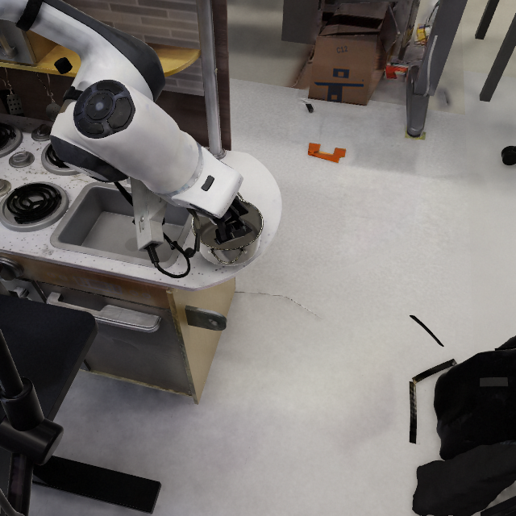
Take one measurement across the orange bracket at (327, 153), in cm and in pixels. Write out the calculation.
True size ≈ 15.6 cm
Opposite edges: (308, 150), (345, 156)
Size in the image = √((345 − 308)² + (156 − 150)²) = 37 px
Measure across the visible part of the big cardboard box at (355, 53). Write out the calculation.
True size ≈ 46.3 cm
Opposite edges: (348, 103), (363, 2)
Size in the image = √((363 − 348)² + (103 − 2)²) = 102 px
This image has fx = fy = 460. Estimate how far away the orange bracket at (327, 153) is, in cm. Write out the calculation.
Distance = focal length × true size / size in the image = 460 × 15.6 / 37 = 193.9 cm
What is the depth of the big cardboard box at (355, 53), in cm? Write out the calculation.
Distance = focal length × true size / size in the image = 460 × 46.3 / 102 = 208.8 cm
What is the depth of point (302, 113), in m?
2.108
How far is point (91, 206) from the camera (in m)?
0.978
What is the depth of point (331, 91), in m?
2.126
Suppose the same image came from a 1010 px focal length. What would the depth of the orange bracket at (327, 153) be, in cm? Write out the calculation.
Distance = focal length × true size / size in the image = 1010 × 15.6 / 37 = 425.8 cm
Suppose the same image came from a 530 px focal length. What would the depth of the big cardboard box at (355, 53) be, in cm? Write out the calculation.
Distance = focal length × true size / size in the image = 530 × 46.3 / 102 = 240.6 cm
